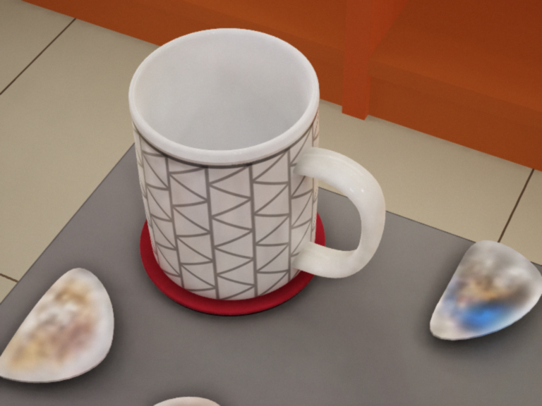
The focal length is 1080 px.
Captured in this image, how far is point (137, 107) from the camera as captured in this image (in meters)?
0.44

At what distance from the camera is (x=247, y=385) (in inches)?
18.23

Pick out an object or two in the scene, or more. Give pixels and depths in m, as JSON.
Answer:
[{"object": "white cup", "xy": [209, 144], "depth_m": 0.514}]

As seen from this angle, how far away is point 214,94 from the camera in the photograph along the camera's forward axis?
49.2 cm

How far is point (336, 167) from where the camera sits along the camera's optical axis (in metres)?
0.43

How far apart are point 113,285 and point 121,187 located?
6.2 cm

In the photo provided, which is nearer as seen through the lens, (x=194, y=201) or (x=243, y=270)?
(x=194, y=201)

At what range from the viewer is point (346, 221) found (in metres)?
0.53

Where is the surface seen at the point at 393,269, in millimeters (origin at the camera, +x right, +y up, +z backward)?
(57, -31, -504)

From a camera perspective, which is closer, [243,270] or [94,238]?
[243,270]

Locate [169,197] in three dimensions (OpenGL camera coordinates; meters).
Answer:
(-0.042, 0.002, -0.445)

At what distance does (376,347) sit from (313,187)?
7.6 cm

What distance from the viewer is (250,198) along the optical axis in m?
0.44

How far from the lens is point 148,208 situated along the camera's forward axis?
47.0 cm

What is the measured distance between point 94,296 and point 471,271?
170 millimetres

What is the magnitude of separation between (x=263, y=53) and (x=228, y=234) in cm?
8.2

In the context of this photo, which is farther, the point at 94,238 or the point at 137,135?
the point at 94,238

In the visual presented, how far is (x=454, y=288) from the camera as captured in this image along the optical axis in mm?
485
